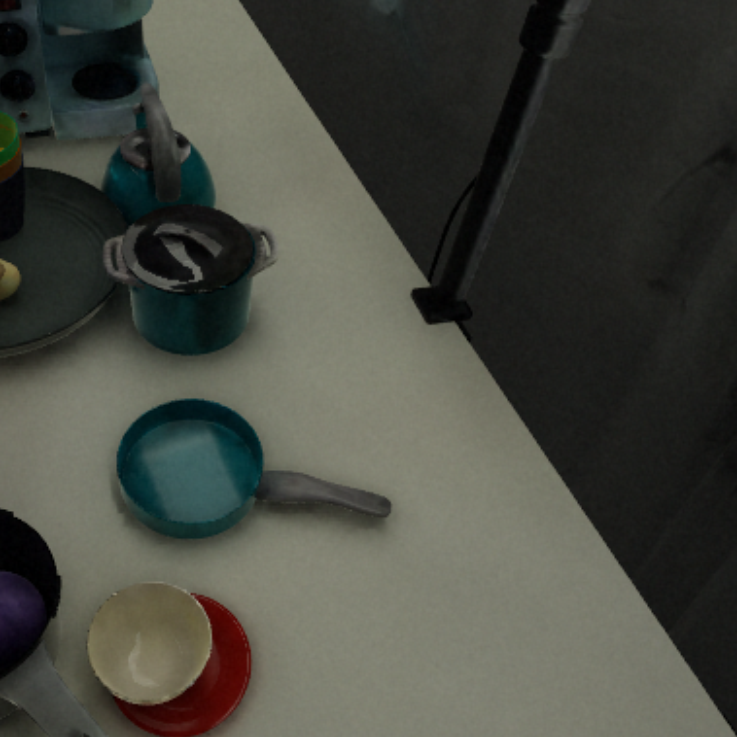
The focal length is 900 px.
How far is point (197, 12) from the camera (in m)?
1.244
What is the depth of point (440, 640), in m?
0.627
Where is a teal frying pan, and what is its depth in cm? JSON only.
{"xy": [185, 473], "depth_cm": 71.3}
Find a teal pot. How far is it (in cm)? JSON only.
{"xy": [168, 323], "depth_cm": 77.1}
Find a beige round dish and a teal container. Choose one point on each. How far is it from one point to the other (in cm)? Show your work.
Beige round dish: pixel (137, 625), depth ≈ 61.4 cm
Teal container: pixel (129, 179), depth ≈ 87.7 cm
Gap across the image ≈ 33.5 cm
Depth gap = 87.7 - 61.4 = 26.3 cm
Distance = sqrt(gap across the image^2 + depth gap^2) = sqrt(33.5^2 + 26.3^2) = 42.6 cm
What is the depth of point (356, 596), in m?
0.648
